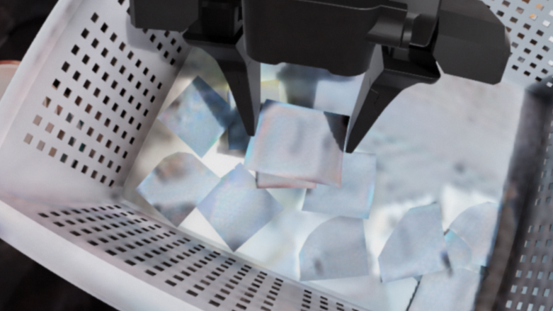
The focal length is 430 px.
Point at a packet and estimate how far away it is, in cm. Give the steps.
Position in the image: (418, 231)
Endpoints: (405, 213), (417, 275)
Span in the image = sqrt((417 - 405)^2 + (275 - 213)^2) = 63 px
Physical span: about 4.7 cm
Depth = focal length * physical span / span in the image = 430 * 4.7 / 63 = 32.1 cm
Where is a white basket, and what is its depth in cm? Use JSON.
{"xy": [435, 152], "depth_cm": 31.9}
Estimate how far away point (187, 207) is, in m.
0.317
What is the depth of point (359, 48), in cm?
13.6
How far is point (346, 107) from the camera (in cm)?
33.1
